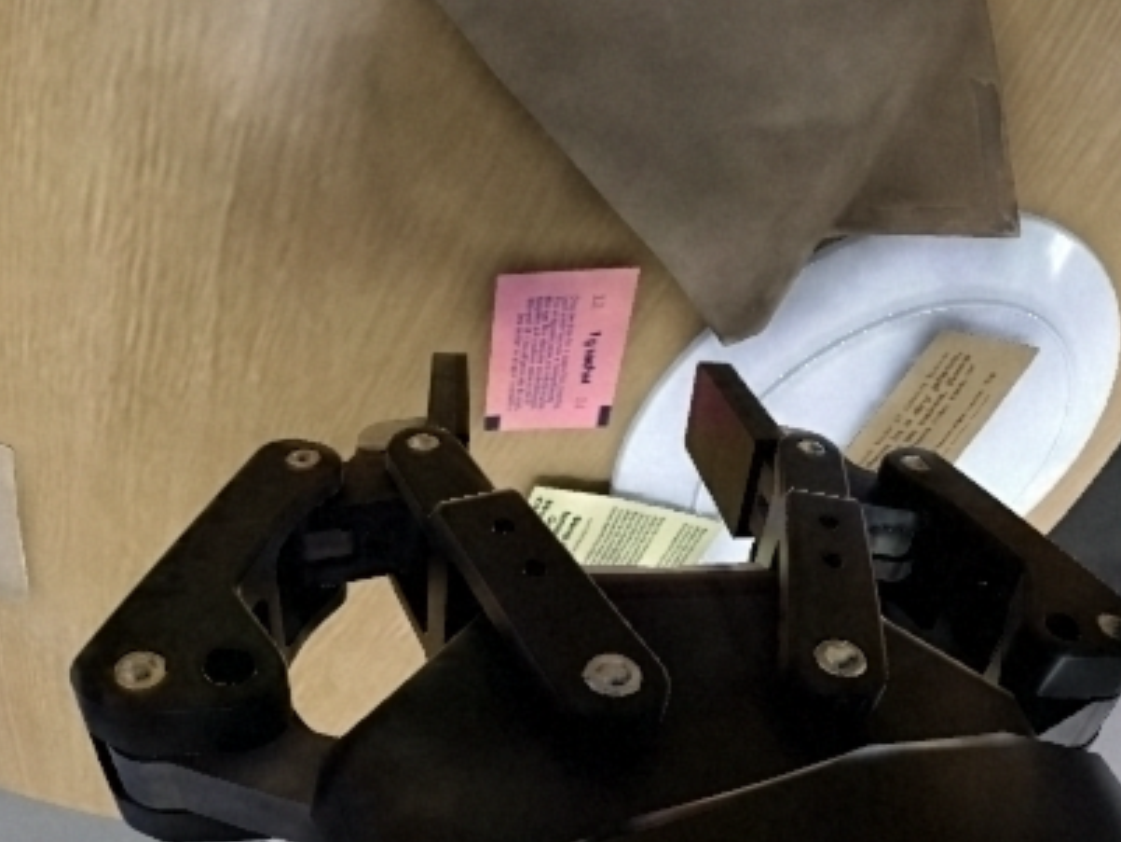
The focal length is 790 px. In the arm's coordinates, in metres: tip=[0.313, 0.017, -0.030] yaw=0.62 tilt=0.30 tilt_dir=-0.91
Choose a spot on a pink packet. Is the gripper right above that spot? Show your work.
Pink packet: at (554, 367)
Going straight down, the gripper lands at: (565, 326)
Error right in the picture ≈ -0.001 m
Error up in the picture ≈ -0.013 m
Picture right, in the arm's axes = (cos(yaw), sin(yaw)) = (cos(0.62), sin(0.62)) = (0.814, 0.581)
Picture up, in the arm's axes = (-sin(yaw), cos(yaw)) = (-0.581, 0.814)
Move = error right · picture right + error up · picture up = -0.001 · (0.814, 0.581) + (-0.013) · (-0.581, 0.814) = (0.007, -0.011) m
Target = tip + move = (0.313, 0.017) + (0.007, -0.011) = (0.320, 0.006) m
Length of the move = √(0.007² + (-0.011)²) = 0.013 m
Lined up (within 0.02 m)? 0.013 < 0.02, so yes
